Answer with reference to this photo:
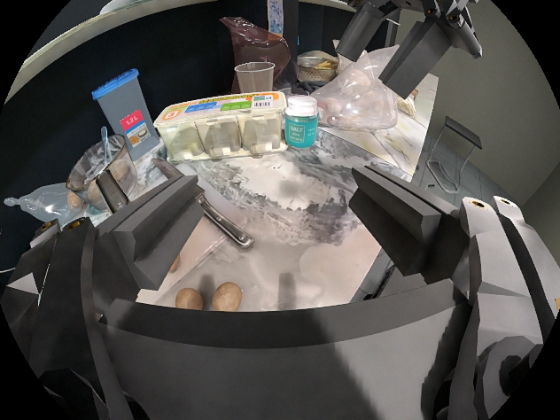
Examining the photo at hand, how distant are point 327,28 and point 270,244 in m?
1.099

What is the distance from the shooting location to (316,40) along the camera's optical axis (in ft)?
2.390

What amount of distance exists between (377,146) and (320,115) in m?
0.140

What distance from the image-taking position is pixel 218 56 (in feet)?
1.550

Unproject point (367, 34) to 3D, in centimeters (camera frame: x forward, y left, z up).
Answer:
(13.3, -8.4, 17.1)

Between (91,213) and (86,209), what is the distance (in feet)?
0.112

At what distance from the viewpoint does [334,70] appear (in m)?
0.518

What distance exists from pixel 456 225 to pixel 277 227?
24.8cm

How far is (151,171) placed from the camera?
359 mm

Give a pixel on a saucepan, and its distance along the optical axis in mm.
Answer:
[97, 177], 231 mm

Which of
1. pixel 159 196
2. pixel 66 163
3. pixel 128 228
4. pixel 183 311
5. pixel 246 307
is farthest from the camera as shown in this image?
pixel 66 163

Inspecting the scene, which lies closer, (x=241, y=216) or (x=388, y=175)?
(x=388, y=175)

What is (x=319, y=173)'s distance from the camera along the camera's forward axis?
0.342 m

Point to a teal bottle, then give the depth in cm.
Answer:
[304, 138], 36.2 cm

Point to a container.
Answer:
[131, 118]

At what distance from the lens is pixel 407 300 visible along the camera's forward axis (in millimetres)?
21

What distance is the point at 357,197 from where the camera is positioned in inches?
3.78

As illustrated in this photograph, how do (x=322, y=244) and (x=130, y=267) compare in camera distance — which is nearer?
(x=130, y=267)

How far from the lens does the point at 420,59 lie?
0.269ft

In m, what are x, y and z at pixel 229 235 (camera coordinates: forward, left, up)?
(0.253, 0.064, -0.032)
